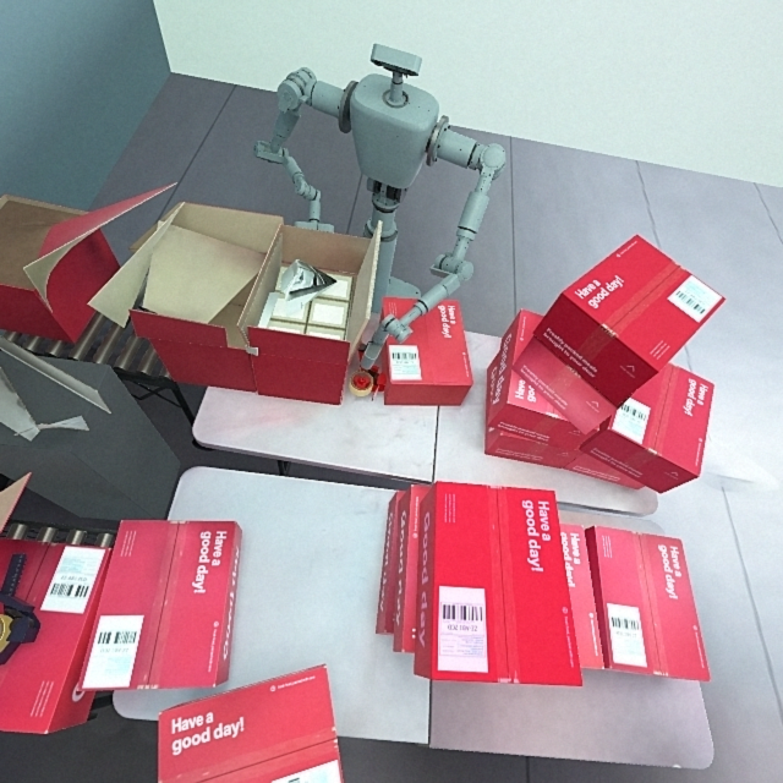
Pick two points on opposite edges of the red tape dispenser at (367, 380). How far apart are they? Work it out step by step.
Physical size: about 13.6 cm
Edge pixels: (353, 374), (384, 389)
Size in the image = sqrt((384 - 353)^2 + (389 - 374)^2) = 34 px
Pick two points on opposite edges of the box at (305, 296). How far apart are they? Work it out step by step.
Physical size: about 61.5 cm
Edge pixels: (289, 398), (316, 230)
Size in the image = sqrt((316 - 289)^2 + (398 - 230)^2) = 170 px
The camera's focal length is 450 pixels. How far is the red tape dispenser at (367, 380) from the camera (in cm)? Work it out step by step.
Depth = focal length * physical size / size in the image = 450 * 13.6 / 34 = 180.0 cm
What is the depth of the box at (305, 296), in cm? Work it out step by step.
Depth = focal length * physical size / size in the image = 450 * 61.5 / 170 = 162.8 cm
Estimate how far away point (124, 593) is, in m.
1.173
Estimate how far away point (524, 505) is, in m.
1.066
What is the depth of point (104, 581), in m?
1.205
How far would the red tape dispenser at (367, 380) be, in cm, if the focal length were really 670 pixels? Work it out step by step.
Depth = focal length * physical size / size in the image = 670 * 13.6 / 34 = 268.0 cm
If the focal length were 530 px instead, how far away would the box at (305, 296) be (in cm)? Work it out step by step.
Depth = focal length * physical size / size in the image = 530 * 61.5 / 170 = 191.7 cm
